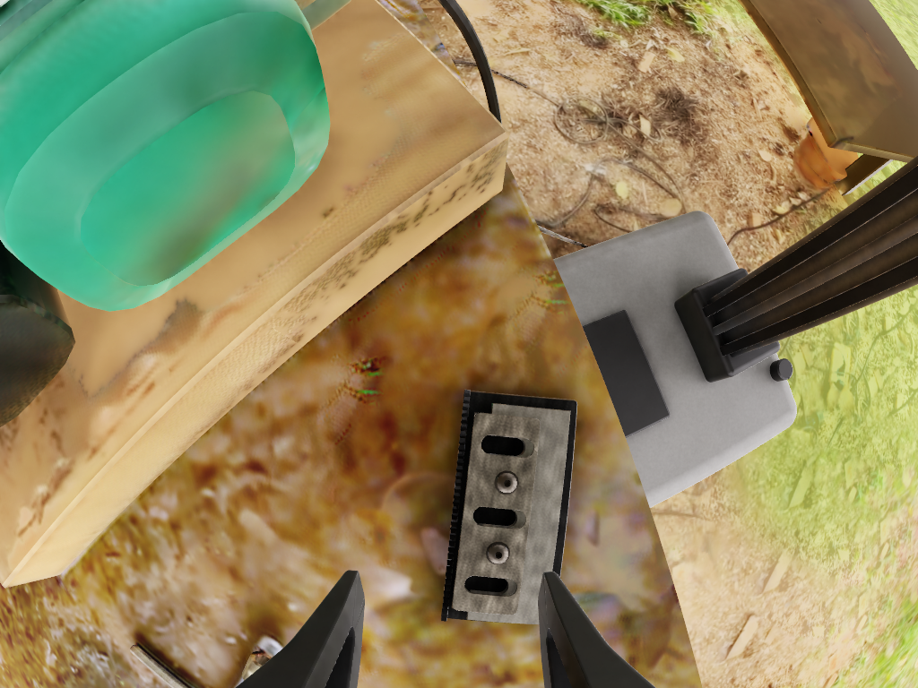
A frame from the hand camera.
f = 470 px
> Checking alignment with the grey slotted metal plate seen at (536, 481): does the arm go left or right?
Should be right.
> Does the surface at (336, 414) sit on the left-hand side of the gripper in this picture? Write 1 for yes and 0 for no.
1
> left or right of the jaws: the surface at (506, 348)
Right for the surface at (506, 348).
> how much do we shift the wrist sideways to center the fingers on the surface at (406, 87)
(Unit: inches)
From here, 0.7in to the left.
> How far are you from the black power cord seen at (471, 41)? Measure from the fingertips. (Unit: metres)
The gap is 0.223m.
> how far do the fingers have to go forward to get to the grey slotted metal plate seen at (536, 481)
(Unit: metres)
Roughly 0.051m ahead of the tips.
